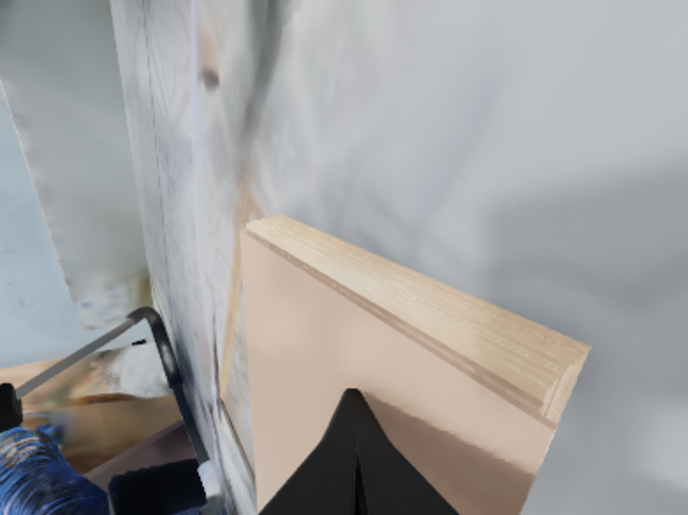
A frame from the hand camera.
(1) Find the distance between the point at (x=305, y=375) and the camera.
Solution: roughly 13.3 cm
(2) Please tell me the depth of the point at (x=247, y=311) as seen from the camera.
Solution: roughly 17.0 cm
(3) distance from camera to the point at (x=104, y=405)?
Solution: roughly 63.1 cm
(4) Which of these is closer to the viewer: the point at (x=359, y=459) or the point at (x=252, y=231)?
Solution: the point at (x=359, y=459)
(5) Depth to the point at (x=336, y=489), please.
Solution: roughly 5.7 cm
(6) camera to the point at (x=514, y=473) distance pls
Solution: roughly 6.8 cm
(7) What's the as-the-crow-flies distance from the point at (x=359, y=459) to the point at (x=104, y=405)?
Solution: roughly 76.4 cm
